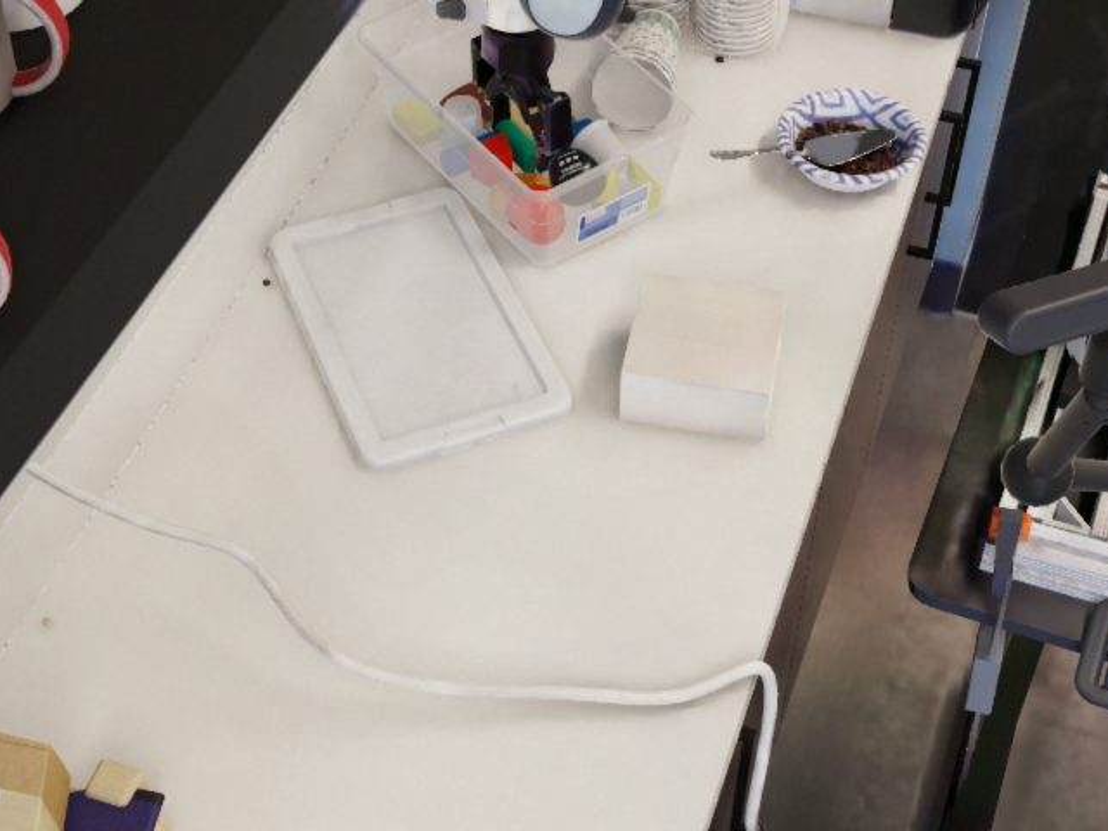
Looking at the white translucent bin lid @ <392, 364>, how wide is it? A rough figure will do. About 0.2m.
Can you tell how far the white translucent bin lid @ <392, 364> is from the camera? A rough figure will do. About 1.7m.
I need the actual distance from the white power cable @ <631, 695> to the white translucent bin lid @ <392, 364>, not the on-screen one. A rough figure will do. About 0.4m.
